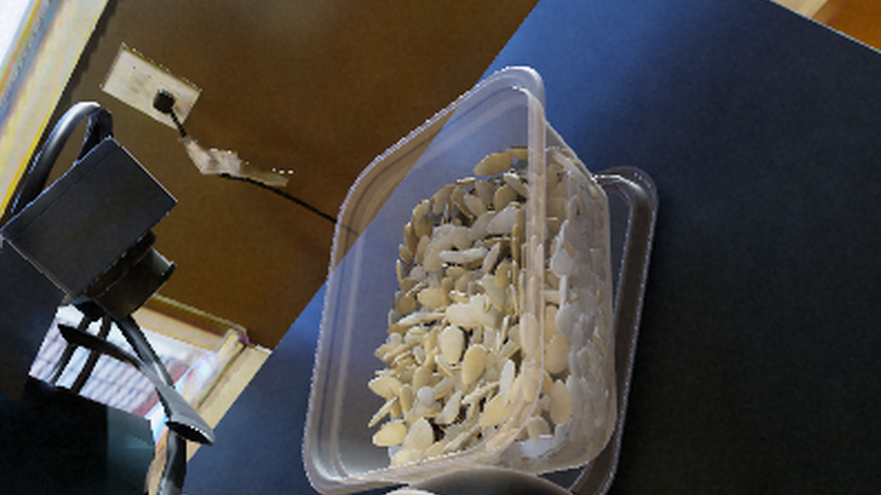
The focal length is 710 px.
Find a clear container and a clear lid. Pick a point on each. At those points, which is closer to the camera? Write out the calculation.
Clear container: pixel (578, 325), depth ≈ 27.8 cm
Clear lid: pixel (629, 216), depth ≈ 32.3 cm
Comparison: 27.8 < 32.3
Answer: clear container
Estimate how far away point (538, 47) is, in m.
0.432
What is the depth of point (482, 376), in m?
0.309
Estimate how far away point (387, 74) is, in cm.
107.2
